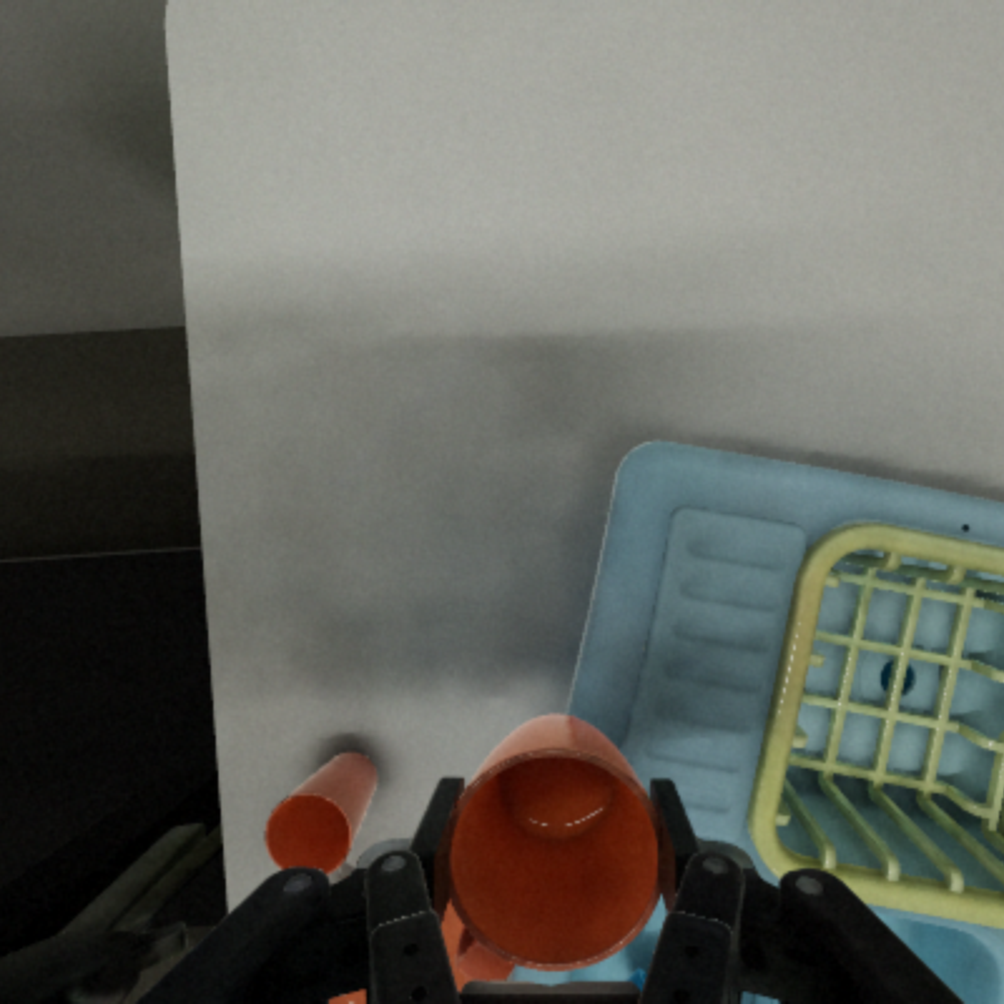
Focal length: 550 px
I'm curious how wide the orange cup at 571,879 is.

It's about 56 mm across.

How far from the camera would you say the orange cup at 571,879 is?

Close to 168 mm.

